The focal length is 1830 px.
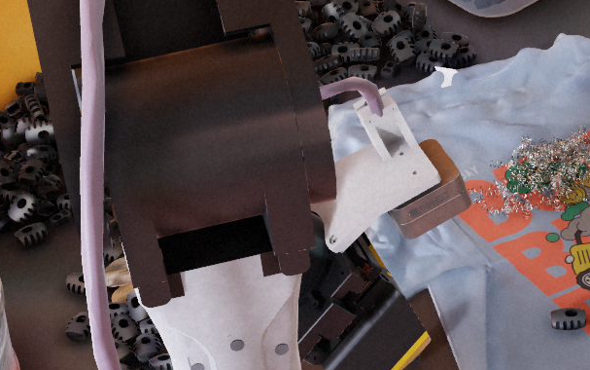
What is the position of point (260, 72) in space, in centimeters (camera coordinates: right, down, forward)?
(-1.1, -3.8, 61.8)

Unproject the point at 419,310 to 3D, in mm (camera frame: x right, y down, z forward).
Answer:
(77, 77, 1123)

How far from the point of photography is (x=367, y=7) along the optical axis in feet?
4.519

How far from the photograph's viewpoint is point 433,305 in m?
1.124

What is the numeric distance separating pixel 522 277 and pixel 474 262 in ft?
0.110

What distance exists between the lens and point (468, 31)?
135.3 cm

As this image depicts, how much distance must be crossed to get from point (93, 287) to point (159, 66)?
79 millimetres

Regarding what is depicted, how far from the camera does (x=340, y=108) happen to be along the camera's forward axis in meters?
1.287

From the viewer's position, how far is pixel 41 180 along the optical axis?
124.5 centimetres

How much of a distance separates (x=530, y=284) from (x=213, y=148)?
546 mm

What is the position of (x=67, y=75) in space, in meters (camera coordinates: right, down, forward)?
(-0.077, -0.037, 0.621)

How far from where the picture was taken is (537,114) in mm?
1259

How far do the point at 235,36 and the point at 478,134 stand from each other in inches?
22.87

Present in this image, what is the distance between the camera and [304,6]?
1362 millimetres

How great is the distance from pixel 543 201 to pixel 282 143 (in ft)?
1.940

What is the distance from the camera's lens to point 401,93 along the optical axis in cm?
129.5

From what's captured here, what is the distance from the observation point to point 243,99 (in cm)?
61.4
